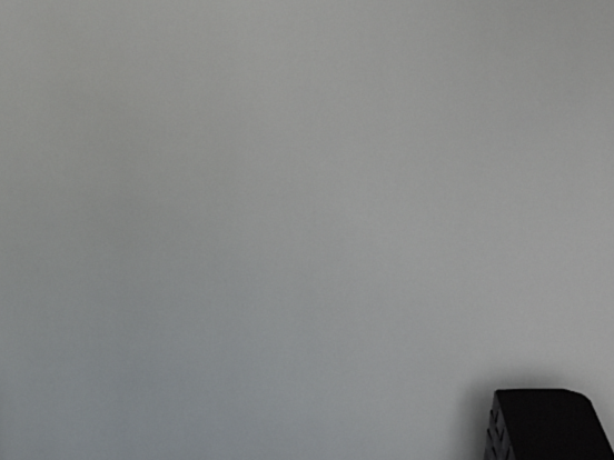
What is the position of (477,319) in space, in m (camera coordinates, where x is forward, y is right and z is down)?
(0.104, 0.014, 0.008)

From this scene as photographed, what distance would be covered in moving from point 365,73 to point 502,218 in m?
0.017

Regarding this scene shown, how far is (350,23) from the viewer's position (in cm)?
10.4

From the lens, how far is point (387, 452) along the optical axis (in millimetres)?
103

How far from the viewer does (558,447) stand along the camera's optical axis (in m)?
0.090

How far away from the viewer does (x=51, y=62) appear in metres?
0.102

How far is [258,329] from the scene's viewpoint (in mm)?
102

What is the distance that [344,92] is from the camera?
10.4cm

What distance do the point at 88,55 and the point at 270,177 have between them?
19 mm

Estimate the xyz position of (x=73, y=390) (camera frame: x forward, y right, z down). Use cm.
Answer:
(10.1, -2.0, 1.4)

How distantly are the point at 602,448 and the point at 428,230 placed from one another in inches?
0.93

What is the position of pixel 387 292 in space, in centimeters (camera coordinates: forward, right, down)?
(10.3, 0.7, 0.5)

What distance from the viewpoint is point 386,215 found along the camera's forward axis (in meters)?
0.104

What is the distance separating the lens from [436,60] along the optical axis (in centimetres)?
10.4

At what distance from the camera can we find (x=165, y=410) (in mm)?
102

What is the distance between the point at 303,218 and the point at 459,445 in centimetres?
2.3

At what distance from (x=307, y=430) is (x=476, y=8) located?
3.9 centimetres
